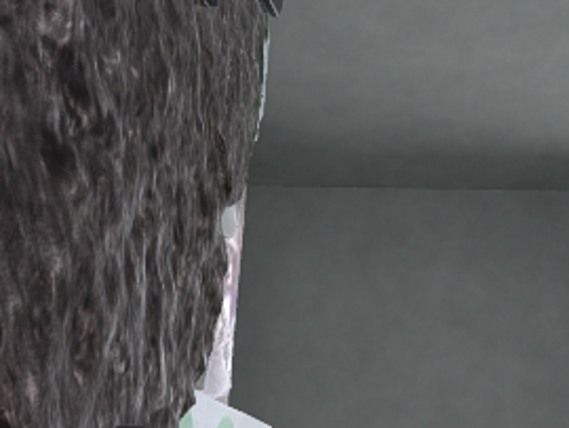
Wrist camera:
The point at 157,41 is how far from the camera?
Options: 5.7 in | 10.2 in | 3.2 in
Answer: 10.2 in
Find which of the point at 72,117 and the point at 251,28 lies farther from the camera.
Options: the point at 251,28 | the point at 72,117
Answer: the point at 251,28
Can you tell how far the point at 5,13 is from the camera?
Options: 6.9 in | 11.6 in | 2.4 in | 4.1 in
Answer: 6.9 in
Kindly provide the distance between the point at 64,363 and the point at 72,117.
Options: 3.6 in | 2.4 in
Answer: 2.4 in
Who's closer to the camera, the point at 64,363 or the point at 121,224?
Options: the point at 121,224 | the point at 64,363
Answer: the point at 64,363
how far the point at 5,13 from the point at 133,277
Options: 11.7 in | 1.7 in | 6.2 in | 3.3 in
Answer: 3.3 in
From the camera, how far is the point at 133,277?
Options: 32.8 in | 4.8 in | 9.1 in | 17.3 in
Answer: 9.1 in
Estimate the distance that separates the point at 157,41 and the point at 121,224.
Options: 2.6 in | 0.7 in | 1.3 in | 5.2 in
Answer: 2.6 in
